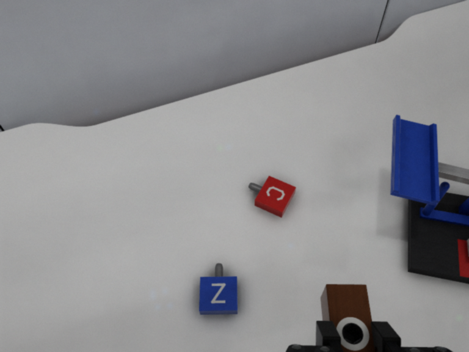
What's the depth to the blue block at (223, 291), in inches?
around 11.9 inches
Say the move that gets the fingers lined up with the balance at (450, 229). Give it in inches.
4.2 inches right, 1.0 inches up
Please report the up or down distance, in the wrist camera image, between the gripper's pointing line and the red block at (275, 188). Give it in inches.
2.1 inches up
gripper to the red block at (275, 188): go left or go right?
left
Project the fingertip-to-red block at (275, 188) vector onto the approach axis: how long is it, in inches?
around 6.2 inches
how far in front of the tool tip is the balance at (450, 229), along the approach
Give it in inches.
around 5.4 inches
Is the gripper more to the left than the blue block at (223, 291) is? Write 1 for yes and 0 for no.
0
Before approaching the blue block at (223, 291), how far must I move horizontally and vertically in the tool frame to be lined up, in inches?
2.4 inches left, 0.5 inches down
